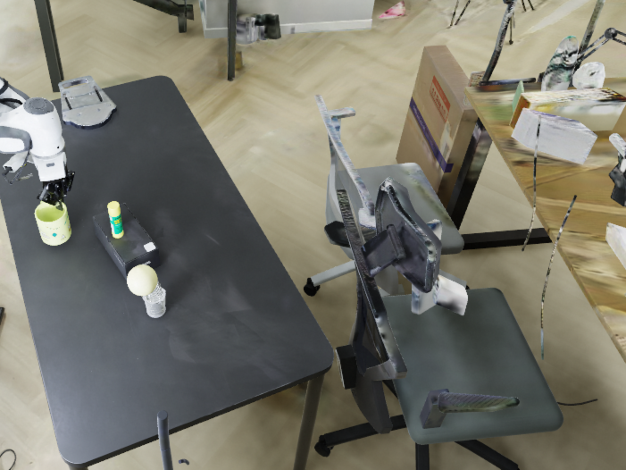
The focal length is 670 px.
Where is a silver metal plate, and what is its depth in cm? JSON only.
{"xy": [88, 103], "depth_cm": 233.9}
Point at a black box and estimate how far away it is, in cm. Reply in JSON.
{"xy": [146, 259], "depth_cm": 178.9}
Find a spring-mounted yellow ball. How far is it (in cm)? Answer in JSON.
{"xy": [147, 277], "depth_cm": 159.3}
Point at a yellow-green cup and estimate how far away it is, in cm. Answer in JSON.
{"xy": [59, 228], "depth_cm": 182.2}
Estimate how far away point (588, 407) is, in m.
2.319
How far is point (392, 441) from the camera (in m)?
2.233
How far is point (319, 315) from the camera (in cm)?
259.2
